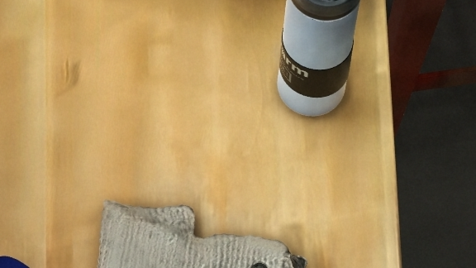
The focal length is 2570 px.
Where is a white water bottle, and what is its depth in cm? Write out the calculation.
Position in the image: (325, 69)
Opposite edges: (280, 49), (351, 60)
Apparent span = √((351 − 280)² + (60 − 49)²) = 72 px
Real span ≈ 7.2 cm
Distance = focal length × real span / apparent span = 2570 × 7.2 / 72 = 257.0 cm
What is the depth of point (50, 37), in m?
2.686
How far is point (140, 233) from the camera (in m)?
2.564
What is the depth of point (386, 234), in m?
2.620
